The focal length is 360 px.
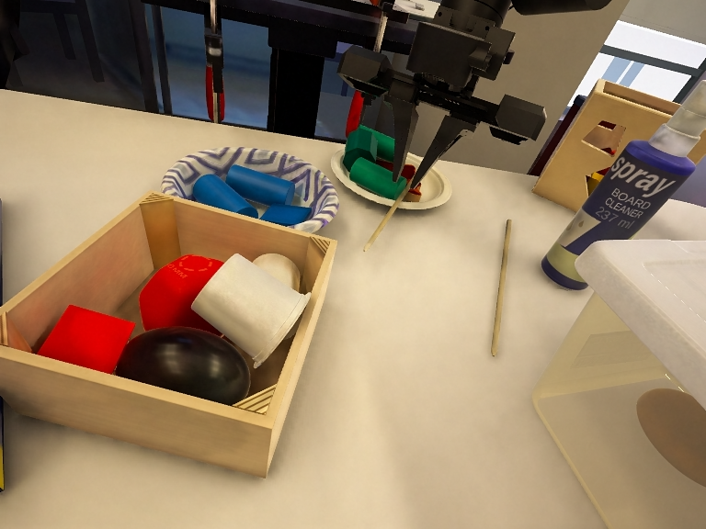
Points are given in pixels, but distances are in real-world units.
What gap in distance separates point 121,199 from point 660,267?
39.5 cm

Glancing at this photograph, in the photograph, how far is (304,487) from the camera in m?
0.184

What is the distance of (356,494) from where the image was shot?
0.187 meters

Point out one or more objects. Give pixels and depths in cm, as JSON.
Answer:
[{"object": "blue cylinder", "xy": [256, 186], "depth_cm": 33.3}, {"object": "wooden skewer", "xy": [382, 224], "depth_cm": 33.6}, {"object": "purple spray bottle", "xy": [646, 163], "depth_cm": 27.8}, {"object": "white container", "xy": [274, 310], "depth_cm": 17.6}]

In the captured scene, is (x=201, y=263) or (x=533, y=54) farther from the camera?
(x=533, y=54)

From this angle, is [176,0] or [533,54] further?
[533,54]

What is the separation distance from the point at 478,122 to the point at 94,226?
340 mm

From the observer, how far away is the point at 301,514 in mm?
175

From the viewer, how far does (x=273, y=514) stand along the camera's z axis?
0.173 metres

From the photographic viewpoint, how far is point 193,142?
42.3 centimetres

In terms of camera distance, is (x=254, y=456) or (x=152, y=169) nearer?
(x=254, y=456)

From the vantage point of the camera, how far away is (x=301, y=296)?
192mm

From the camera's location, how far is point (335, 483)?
7.43 inches

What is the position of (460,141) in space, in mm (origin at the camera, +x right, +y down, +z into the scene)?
(501, -574, 1664)

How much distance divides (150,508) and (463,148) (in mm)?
1775

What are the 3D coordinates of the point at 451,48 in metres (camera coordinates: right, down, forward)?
(0.070, -0.152, 0.251)

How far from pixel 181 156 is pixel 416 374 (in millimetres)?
340

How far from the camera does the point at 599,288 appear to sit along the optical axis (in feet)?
0.565
